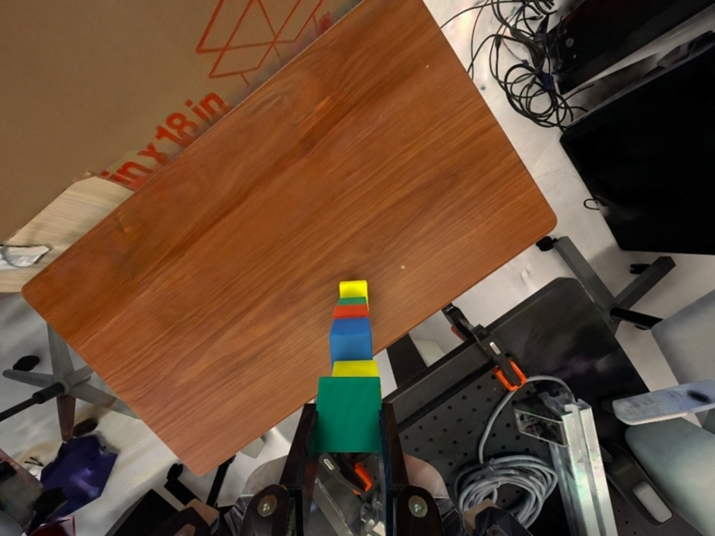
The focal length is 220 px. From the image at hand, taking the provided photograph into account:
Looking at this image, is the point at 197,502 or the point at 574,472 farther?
the point at 574,472

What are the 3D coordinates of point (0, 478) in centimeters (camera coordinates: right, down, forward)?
(-88.5, 52.2, 55.0)

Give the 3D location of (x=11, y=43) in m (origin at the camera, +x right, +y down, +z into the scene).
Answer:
(-0.236, -0.153, 0.152)

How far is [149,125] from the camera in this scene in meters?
0.236

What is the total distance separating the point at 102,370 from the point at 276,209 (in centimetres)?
31.4

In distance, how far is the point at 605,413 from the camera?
0.335 meters

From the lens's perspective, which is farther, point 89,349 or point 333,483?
point 333,483

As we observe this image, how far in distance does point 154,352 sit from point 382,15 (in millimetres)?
486

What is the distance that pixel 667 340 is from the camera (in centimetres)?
60.7

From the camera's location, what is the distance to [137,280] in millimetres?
277

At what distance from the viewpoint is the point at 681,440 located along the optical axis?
0.286 meters

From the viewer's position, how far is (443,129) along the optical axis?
0.258 metres

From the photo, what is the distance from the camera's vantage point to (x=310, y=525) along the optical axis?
0.356m

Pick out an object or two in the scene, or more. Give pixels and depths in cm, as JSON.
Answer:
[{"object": "green block", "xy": [347, 412], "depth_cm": 9.7}, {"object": "coiled grey cable", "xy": [477, 484], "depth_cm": 30.2}]

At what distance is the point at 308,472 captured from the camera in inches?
3.05

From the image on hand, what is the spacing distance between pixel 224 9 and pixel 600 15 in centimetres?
122.8

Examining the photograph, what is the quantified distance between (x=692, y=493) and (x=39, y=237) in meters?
0.839

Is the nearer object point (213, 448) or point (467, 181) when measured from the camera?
point (467, 181)
